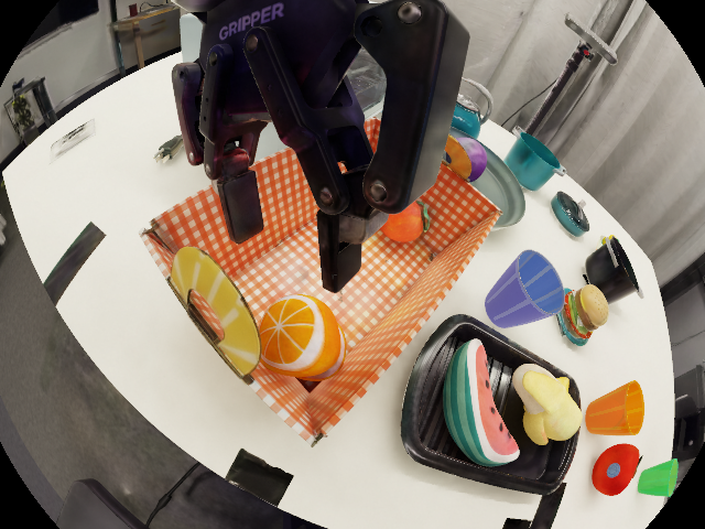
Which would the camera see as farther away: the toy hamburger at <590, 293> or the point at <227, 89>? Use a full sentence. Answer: Comparing how far the toy hamburger at <590, 293> and the point at <227, 89> are from the camera, the farther is the toy hamburger at <590, 293>.
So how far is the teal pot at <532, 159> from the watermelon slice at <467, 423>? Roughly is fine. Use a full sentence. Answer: The teal pot at <532, 159> and the watermelon slice at <467, 423> are 49 cm apart.
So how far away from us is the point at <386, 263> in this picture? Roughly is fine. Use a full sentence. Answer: Along the camera's viewing axis, the point at <386, 263> is 29 cm out.
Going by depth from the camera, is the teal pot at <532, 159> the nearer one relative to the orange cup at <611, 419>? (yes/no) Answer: no
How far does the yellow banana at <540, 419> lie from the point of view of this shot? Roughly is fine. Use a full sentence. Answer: In this image, the depth of the yellow banana at <540, 419> is roughly 20 cm.
